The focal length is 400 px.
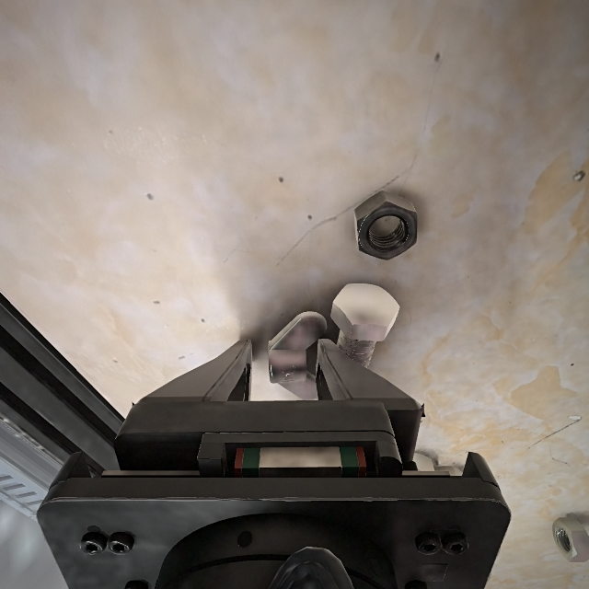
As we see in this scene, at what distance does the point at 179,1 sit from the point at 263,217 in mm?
68

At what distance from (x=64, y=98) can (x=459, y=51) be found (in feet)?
0.397

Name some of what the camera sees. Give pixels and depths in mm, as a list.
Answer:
- silver fastener [284,366]: 170 mm
- silver nut [571,536]: 268 mm
- dark grey nut [386,245]: 144 mm
- silver screw [355,306]: 153 mm

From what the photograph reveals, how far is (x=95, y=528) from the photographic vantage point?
88 millimetres

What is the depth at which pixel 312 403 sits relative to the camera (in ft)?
0.350

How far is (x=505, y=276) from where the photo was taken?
0.530 feet

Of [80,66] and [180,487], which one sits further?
[80,66]

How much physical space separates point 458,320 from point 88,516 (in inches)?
6.00

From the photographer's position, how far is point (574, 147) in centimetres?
13.1

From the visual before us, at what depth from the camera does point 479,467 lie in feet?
0.297

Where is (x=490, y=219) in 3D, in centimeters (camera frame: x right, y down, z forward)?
(7.3, -2.8, 14.7)

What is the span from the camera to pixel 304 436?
96mm

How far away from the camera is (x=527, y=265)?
6.23 inches

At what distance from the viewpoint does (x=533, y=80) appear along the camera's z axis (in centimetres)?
12.0

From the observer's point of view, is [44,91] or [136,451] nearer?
[136,451]

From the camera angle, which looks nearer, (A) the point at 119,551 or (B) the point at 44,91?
(A) the point at 119,551

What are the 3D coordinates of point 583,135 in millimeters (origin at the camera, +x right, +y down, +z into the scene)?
(94, -52, 129)

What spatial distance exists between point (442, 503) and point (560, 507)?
0.865 feet
